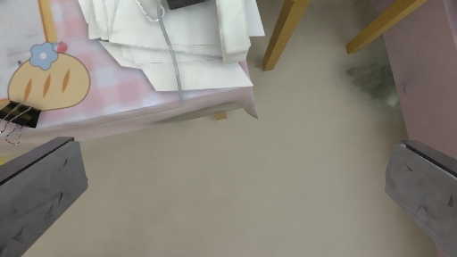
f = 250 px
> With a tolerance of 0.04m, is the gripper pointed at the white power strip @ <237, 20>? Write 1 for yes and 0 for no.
0
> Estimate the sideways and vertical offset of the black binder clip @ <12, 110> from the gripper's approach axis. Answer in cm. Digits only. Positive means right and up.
(-27.9, -5.0)
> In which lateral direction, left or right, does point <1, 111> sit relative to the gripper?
left
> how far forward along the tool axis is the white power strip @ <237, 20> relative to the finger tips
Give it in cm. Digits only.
23.0
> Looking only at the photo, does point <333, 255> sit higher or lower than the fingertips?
lower
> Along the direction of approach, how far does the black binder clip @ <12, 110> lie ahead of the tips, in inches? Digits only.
9.6
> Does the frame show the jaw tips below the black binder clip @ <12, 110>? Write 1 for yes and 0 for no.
1
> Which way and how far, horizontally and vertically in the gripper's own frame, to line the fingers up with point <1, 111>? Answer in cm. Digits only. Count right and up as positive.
(-29.3, -5.1)
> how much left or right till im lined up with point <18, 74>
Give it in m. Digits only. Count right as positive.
-0.287
